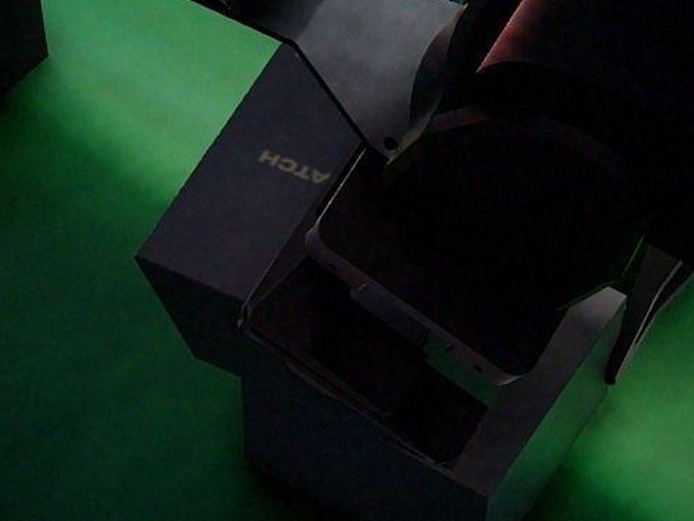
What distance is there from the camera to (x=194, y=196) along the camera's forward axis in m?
0.64

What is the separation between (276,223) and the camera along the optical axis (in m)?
0.63

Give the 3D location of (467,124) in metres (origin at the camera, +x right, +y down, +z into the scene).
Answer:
(0.026, -0.030, 0.482)

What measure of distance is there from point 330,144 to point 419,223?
0.324 ft

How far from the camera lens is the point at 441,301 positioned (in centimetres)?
54.6

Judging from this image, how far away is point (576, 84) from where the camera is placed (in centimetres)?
45.5

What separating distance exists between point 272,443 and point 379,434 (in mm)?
72

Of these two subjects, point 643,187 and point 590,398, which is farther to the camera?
point 590,398

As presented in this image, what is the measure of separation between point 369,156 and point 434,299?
39 mm

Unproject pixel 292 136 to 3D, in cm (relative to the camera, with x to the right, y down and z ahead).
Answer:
(-1.6, -3.6, 64.7)

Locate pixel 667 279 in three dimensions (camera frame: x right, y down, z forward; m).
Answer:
(0.106, 0.006, 0.727)

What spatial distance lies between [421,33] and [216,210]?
10.8cm

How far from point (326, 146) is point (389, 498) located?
12.4 cm

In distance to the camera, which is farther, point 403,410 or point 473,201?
point 403,410

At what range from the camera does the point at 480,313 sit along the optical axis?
0.55 metres

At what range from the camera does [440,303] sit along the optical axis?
0.55m

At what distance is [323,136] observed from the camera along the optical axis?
644 mm

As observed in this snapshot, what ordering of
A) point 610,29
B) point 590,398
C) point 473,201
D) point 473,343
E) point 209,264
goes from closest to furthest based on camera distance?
1. point 610,29
2. point 473,201
3. point 473,343
4. point 209,264
5. point 590,398

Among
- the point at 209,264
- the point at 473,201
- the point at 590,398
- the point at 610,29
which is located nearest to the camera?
the point at 610,29

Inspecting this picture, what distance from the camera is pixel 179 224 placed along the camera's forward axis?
640 mm

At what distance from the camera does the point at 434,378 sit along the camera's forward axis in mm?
571

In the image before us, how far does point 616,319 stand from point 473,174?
22.7 cm

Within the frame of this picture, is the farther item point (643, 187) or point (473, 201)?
point (473, 201)
